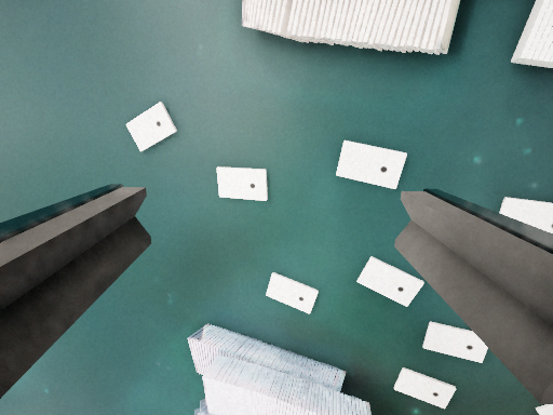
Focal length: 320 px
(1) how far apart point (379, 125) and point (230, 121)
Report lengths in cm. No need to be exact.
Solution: About 9 cm
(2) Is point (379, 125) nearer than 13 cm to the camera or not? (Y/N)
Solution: N
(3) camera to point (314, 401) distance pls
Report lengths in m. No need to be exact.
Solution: About 0.21 m
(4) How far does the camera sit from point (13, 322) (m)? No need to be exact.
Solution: About 0.05 m
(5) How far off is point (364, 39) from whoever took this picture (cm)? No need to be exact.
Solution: About 14 cm
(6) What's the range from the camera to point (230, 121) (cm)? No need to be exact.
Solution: About 20 cm
